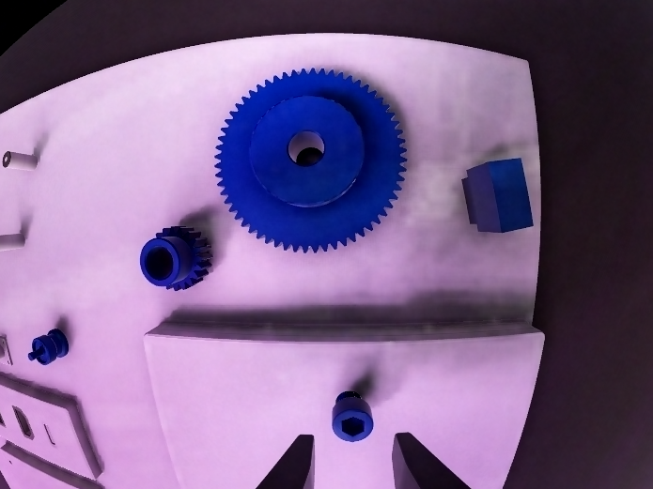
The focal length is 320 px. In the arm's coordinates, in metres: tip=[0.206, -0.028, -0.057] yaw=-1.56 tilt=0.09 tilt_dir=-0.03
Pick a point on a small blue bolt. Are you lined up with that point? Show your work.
Small blue bolt: at (348, 407)
Where the gripper would land: (351, 420)
Offset right in the image ~ -0.001 m
Offset up in the image ~ 0.006 m
Image right, in the arm's axes = (cos(yaw), sin(yaw)) = (cos(-1.56), sin(-1.56)) = (0.011, -1.000)
Image up, in the arm's axes = (-sin(yaw), cos(yaw)) = (1.000, 0.011)
Move = offset right * image right + offset up * image up = -0.001 * (0.011, -1.000) + 0.006 * (1.000, 0.011) = (0.006, 0.001) m
Target = tip + move = (0.206, -0.028) + (0.006, 0.001) = (0.212, -0.027) m
Distance to move = sqrt(0.006**2 + 0.001**2) = 0.006 m
Lined up (within 0.02 m)? 0.006 < 0.02, so yes
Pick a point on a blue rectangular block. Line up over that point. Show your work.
Blue rectangular block: at (500, 191)
Where the gripper would land: (351, 420)
Offset right in the image ~ 0.043 m
Offset up in the image ~ 0.072 m
Image right, in the arm's axes = (cos(yaw), sin(yaw)) = (cos(-1.56), sin(-1.56)) = (0.011, -1.000)
Image up, in the arm's axes = (-sin(yaw), cos(yaw)) = (1.000, 0.011)
Move = offset right * image right + offset up * image up = 0.043 * (0.011, -1.000) + 0.072 * (1.000, 0.011) = (0.072, -0.042) m
Target = tip + move = (0.206, -0.028) + (0.072, -0.042) = (0.278, -0.070) m
Distance to move = sqrt(0.072**2 + (-0.042)**2) = 0.083 m
Already lined up (within 0.02 m)? 0.083 >= 0.02, so no
